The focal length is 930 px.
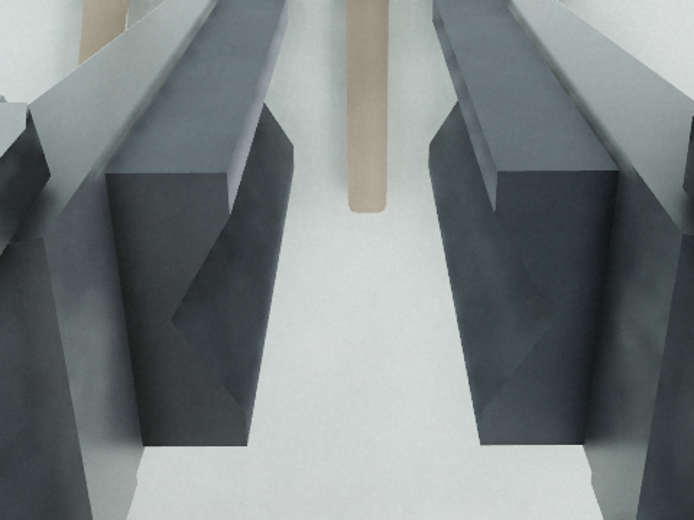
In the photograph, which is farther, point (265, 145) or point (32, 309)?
point (265, 145)

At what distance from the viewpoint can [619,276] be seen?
5.7 cm

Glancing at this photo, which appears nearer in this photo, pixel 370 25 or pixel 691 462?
pixel 691 462

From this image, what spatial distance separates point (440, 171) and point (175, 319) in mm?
49

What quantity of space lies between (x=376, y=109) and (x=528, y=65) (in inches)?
1.75

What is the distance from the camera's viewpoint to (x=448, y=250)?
3.52 inches

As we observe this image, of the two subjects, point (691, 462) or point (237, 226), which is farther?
point (237, 226)

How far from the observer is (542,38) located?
8.4 cm

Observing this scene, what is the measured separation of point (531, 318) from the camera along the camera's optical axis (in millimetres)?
65

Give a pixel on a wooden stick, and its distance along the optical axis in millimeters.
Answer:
[359, 35], 117 millimeters

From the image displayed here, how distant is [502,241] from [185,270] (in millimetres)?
29

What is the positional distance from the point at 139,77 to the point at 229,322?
0.81 inches

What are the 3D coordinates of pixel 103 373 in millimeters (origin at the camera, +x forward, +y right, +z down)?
(57, -15, 7)

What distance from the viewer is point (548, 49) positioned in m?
0.080

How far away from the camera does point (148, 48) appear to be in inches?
3.23

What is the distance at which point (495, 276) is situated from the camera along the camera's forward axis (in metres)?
0.075

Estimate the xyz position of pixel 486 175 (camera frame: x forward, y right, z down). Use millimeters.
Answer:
(62, 9, -6)

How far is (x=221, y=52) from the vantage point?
8.4cm
